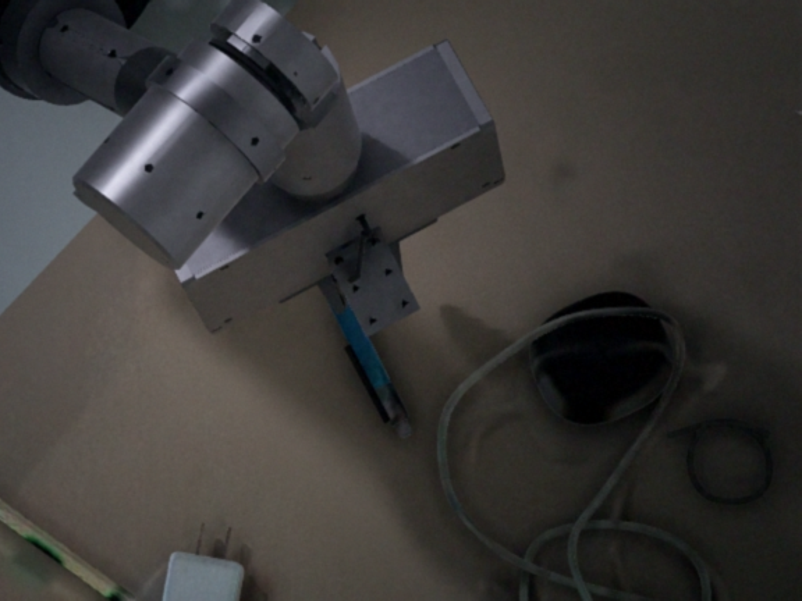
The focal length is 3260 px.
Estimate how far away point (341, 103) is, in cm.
128.3
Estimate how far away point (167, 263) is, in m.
1.232
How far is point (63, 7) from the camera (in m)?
1.325
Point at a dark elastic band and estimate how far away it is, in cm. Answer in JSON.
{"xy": [733, 423], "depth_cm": 156.7}
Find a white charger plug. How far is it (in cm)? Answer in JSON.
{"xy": [199, 580], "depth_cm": 155.4}
